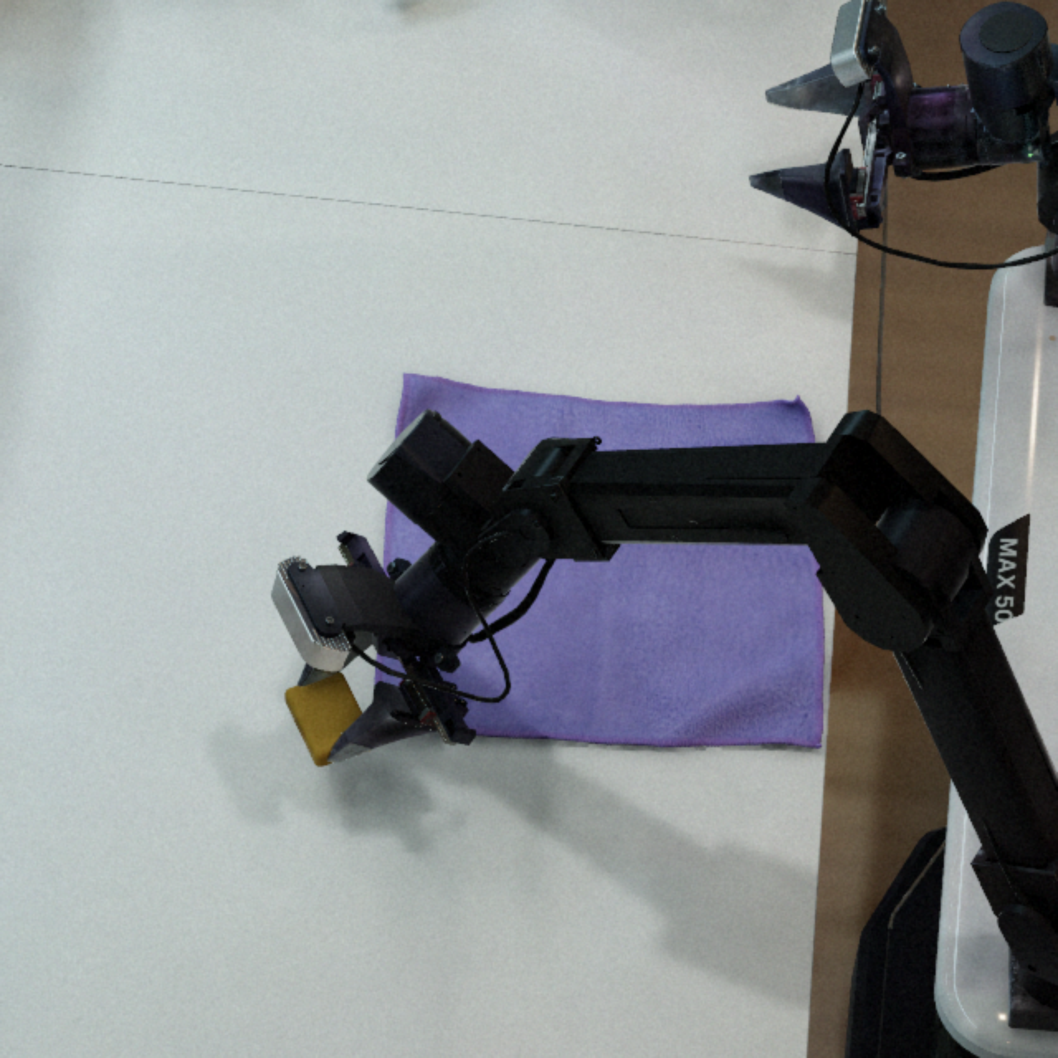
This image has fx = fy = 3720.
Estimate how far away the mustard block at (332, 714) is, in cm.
242.1
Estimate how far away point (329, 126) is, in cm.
280.3
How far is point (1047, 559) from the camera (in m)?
2.569
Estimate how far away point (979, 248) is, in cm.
378.3
